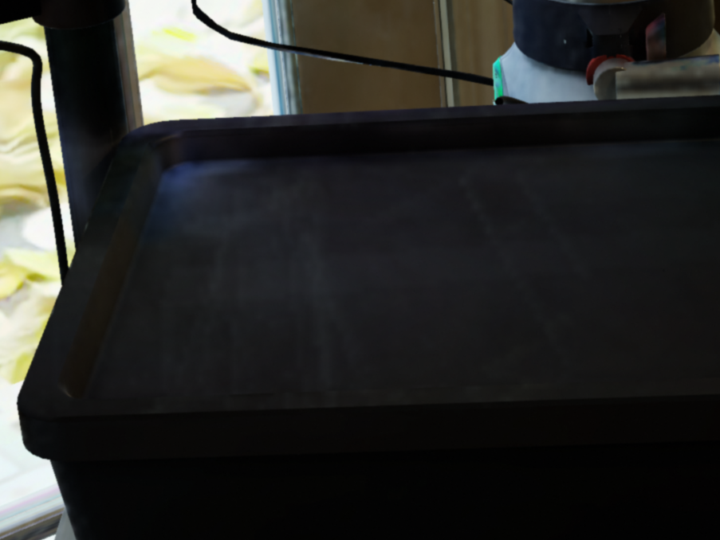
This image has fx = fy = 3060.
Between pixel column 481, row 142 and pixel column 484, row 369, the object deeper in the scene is pixel column 481, row 142.
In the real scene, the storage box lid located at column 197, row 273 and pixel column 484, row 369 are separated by 0.19 m, point to point.
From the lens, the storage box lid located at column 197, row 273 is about 1.52 m away.
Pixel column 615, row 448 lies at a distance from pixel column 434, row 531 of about 0.09 m.
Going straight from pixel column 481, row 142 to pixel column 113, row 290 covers 0.24 m.
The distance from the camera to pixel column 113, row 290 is 1.50 m.
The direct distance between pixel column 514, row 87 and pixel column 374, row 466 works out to 0.49 m.
